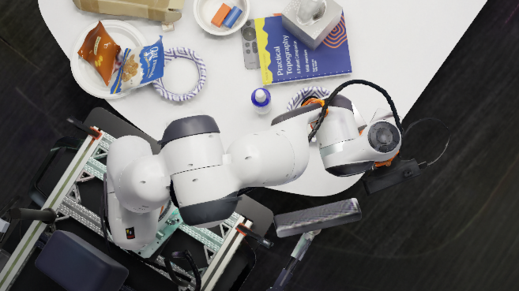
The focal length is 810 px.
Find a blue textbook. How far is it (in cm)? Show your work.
Pixel: (276, 52)
Edge pixels: (258, 50), (347, 38)
Apparent span = sqrt((347 - 258)^2 + (50 - 38)^2) = 90 px
Actual span: about 24.3 cm
Distance = focal length * actual span / apparent span = 810 * 24.3 / 90 = 218.7 cm
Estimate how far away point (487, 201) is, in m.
2.899
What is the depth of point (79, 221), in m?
2.157
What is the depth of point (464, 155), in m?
2.928
